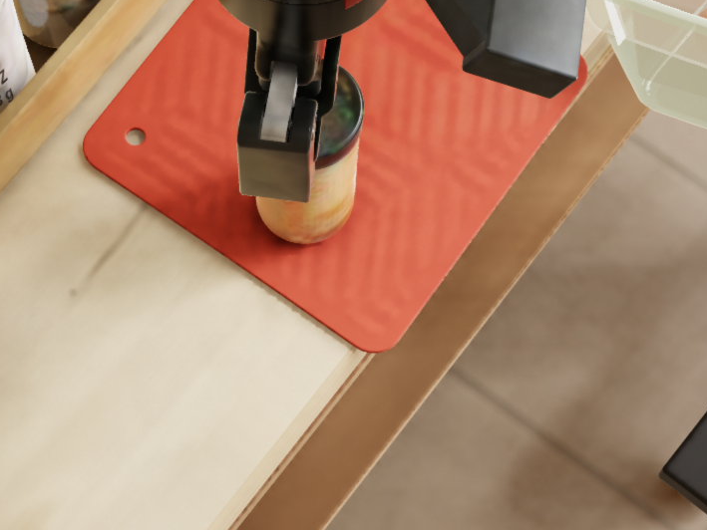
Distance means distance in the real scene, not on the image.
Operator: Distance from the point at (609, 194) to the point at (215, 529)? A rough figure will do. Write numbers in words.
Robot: One hundred ten centimetres.
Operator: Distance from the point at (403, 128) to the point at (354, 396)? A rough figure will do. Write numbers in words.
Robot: Seventy-seven centimetres.
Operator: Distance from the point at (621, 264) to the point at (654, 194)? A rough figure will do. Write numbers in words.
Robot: Eight centimetres.
